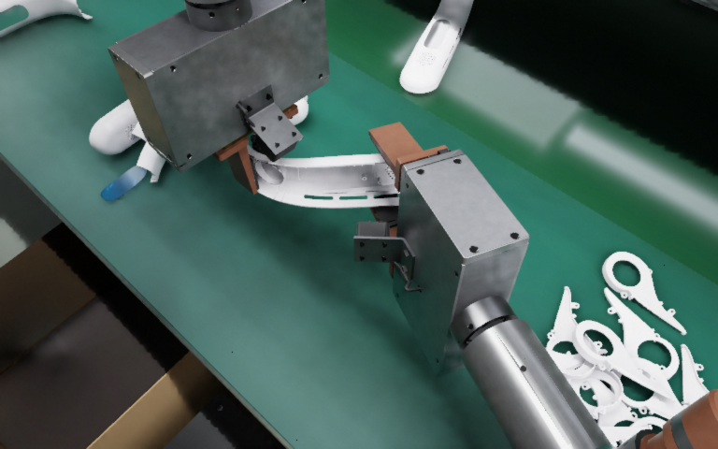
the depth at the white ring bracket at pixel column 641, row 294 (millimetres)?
roughly 551 mm
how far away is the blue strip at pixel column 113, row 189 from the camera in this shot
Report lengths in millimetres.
roughly 658 mm
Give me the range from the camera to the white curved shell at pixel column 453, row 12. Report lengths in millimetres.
roughly 783 mm
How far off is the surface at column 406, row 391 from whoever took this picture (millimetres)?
roughly 521 mm
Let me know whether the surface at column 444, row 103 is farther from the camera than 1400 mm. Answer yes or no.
no
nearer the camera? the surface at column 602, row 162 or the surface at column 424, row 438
the surface at column 424, row 438
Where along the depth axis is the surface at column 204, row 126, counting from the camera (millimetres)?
roughly 387 mm
